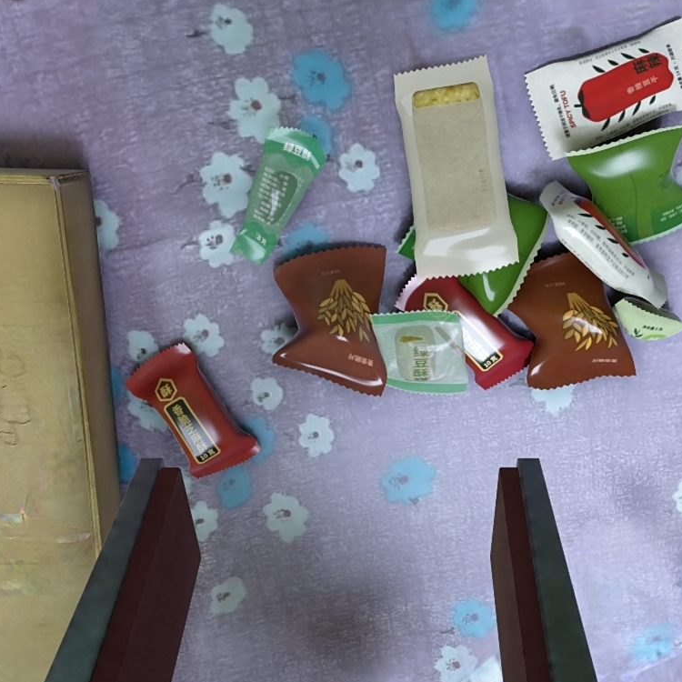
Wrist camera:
| gripper lateral delta to the beige packet @ (434,144) | right by 24 mm |
| gripper lateral delta to the green packet @ (641,174) | right by 113 mm |
| gripper lateral delta to point (115,32) | left by 114 mm |
